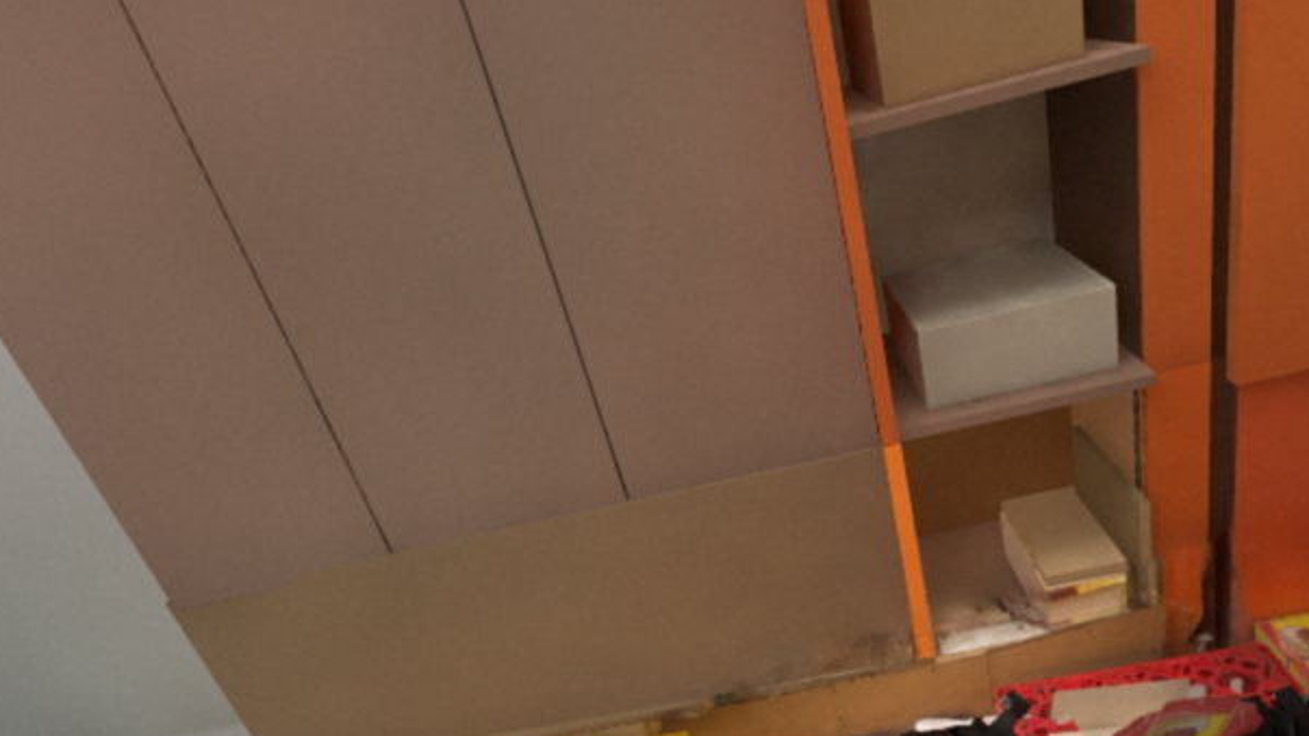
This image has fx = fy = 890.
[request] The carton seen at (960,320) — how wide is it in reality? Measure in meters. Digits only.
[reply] 0.39
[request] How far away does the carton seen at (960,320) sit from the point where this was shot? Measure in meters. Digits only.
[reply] 1.42
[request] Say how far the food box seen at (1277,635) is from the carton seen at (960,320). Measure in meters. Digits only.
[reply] 0.84
